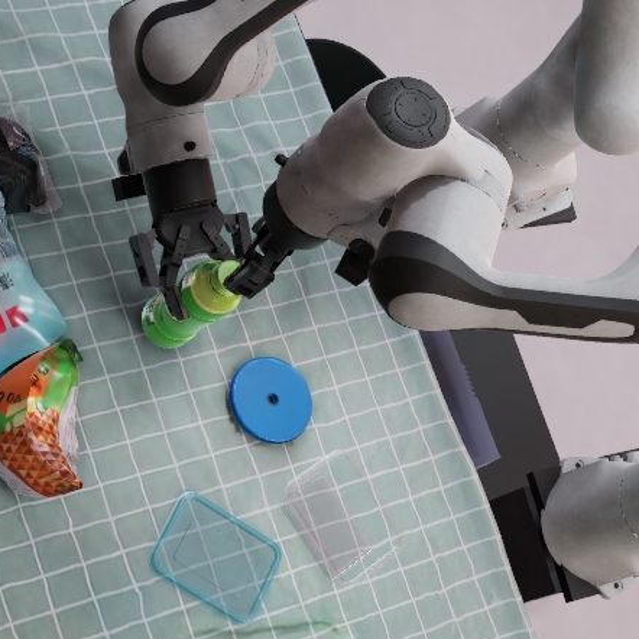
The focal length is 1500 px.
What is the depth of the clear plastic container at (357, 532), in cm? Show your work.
Actual span ~ 14.2 cm
Edge pixels: (307, 468), (375, 572)
Apparent span = sqrt((375 - 307)**2 + (572 - 468)**2) = 124 px
Distance from the camera = focal length * actual span / apparent span = 1500 * 14.2 / 124 = 171.8 cm
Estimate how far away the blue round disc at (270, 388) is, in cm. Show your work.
Actual span ~ 10.8 cm
Edge pixels: (270, 357), (270, 443)
Apparent span = 443 - 357 = 86 px
Distance from the camera = focal length * actual span / apparent span = 1500 * 10.8 / 86 = 188.4 cm
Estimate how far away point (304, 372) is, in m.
1.834
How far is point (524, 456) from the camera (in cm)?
262.8
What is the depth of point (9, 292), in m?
1.672
